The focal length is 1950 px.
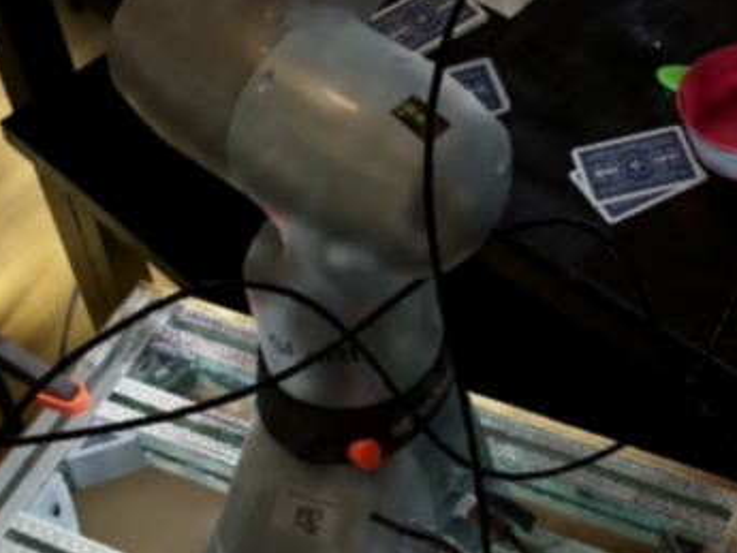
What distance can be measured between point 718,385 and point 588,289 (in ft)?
0.39

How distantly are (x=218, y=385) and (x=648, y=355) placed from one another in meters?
0.33

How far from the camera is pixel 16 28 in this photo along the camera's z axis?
2.04 meters

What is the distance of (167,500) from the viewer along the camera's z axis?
1.37 metres

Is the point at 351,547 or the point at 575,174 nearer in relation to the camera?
the point at 351,547

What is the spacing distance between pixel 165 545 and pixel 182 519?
0.074ft

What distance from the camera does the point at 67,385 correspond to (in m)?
1.37

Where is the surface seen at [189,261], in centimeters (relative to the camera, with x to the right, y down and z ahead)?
(-17.4, -1.5, 191.0)

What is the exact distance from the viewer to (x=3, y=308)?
8.217 ft

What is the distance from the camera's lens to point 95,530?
1360mm

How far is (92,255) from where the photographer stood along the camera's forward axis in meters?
2.20

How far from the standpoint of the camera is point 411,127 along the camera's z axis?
95.9 cm

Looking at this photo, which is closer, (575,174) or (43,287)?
(575,174)

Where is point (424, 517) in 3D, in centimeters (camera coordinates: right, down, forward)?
(3.5, 15.0, 121.6)

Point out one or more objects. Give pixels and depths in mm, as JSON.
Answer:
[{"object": "playing cards", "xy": [661, 169], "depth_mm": 1492}]

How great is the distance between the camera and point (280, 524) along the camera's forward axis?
1186mm

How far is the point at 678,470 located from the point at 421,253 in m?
0.42

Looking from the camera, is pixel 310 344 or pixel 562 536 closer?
pixel 310 344
